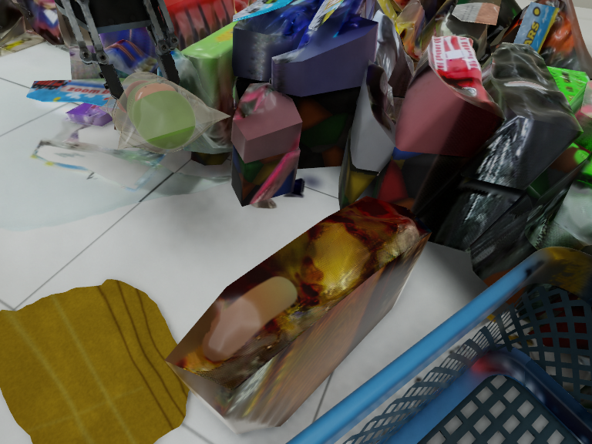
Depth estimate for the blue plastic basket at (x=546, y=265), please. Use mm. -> approximately 299 millimeters
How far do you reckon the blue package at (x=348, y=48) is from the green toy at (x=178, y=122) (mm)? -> approximately 255 millimeters
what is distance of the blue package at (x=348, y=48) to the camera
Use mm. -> approximately 392 millimeters
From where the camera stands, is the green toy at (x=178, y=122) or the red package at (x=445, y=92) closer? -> the green toy
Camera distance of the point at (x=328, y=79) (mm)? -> approximately 419 millimeters
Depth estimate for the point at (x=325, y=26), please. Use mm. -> approximately 405 millimeters
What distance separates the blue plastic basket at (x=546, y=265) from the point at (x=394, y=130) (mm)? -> approximately 231 millimeters
